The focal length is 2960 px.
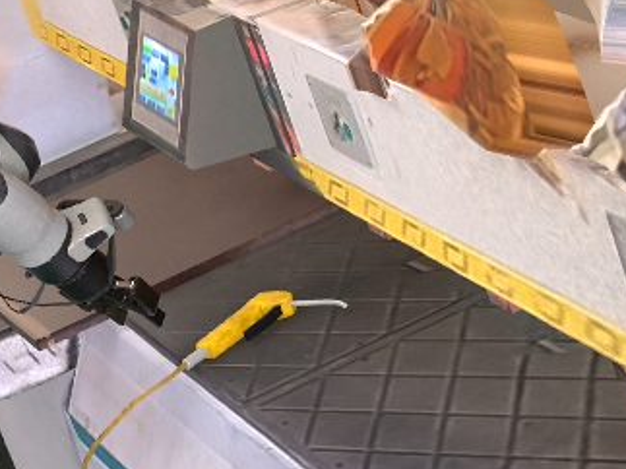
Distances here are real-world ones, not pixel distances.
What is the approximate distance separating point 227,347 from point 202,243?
39.7cm

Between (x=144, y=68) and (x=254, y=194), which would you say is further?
(x=254, y=194)

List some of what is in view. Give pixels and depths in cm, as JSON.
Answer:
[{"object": "touch screen control box", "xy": [225, 119], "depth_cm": 379.4}, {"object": "yellow air blow gun", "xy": [223, 338], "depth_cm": 400.3}]

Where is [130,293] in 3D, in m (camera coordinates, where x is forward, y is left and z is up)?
(3.939, 0.243, -0.079)

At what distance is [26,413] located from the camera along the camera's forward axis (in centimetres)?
483.1

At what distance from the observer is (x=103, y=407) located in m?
4.278

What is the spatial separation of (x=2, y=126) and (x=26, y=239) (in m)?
0.166

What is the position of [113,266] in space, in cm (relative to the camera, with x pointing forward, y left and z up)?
(394.3, 26.6, -4.3)

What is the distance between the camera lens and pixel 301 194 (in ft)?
14.542

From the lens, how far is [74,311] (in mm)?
4289

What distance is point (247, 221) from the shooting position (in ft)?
14.436

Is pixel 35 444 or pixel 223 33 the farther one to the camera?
pixel 35 444

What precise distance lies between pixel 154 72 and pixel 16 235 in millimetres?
291

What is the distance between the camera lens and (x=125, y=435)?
4181mm

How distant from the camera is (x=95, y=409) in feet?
14.132

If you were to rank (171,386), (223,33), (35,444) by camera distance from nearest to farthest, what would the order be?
(223,33) < (171,386) < (35,444)

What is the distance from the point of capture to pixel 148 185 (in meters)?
4.708

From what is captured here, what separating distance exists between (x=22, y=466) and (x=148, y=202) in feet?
2.425
